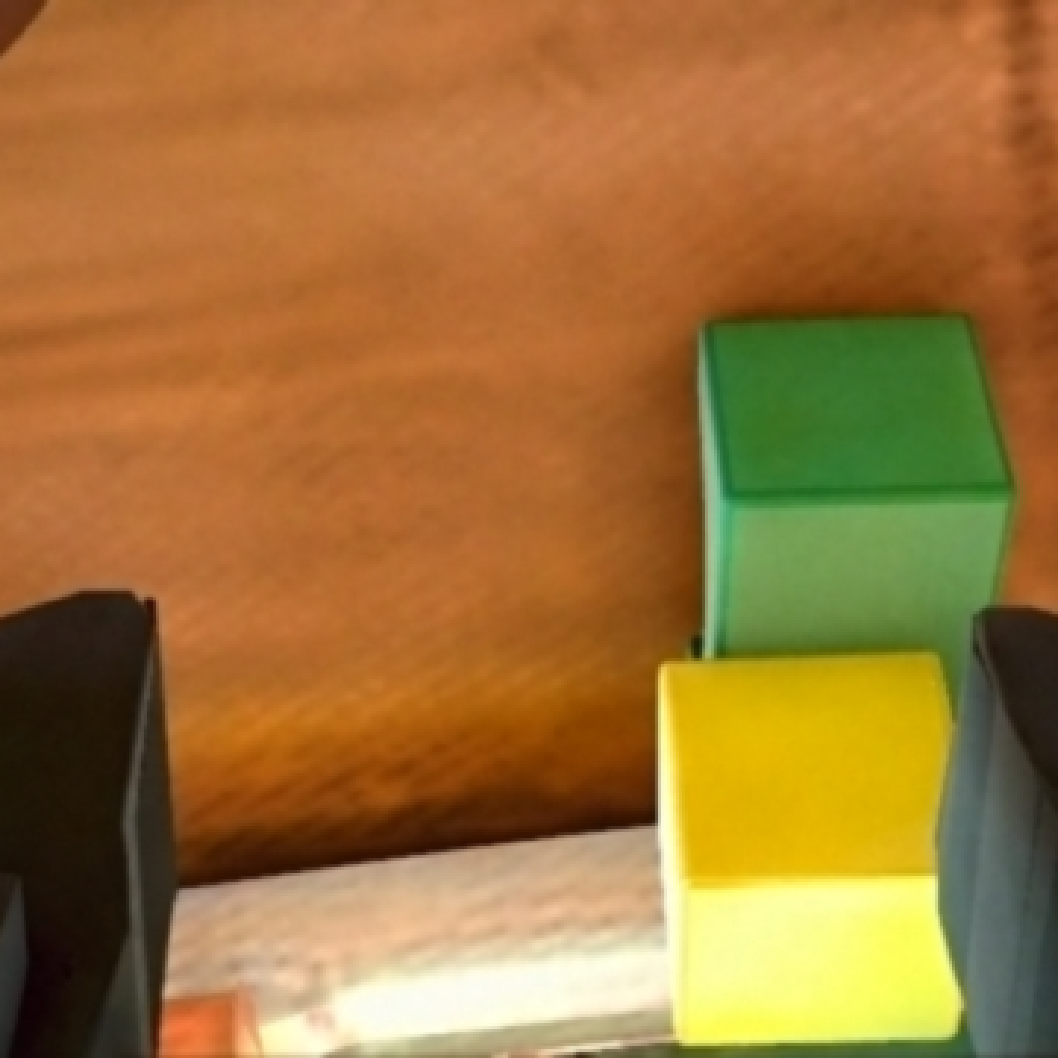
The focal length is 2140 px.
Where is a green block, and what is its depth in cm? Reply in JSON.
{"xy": [850, 553], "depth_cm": 21.9}
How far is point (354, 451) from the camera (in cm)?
25.0
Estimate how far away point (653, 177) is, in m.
0.223
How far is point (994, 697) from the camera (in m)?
0.132
